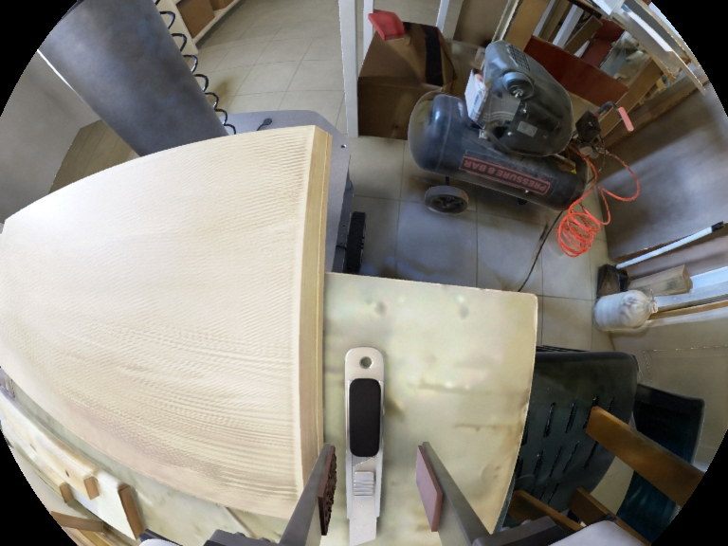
Relative to the white jug located at (634, 313), how far back does the black open container located at (613, 282) sit, in mm? Spell it out.
Two hundred eighty-four millimetres
camera to the wooden stool located at (615, 434) distance pls
I need it in mm. Spell it out.
Two hundred fifty-two millimetres
Compute the depth of point (140, 234) in camera coordinates. I need it in mm. Spell it out.
One hundred sixty millimetres
Tell which is farther away: point (232, 431) or the black air compressor located at (446, 130).
The black air compressor located at (446, 130)
which is deeper the utility knife located at (360, 456) or point (576, 387)
Point (576, 387)
Roughly how far is point (199, 512) from the white jug located at (634, 313) in the actual scene, in mm? Spell it out.
One thousand two hundred ninety millimetres
quick q: point (456, 120) farther from cam than point (199, 512)? Return a boolean.
True
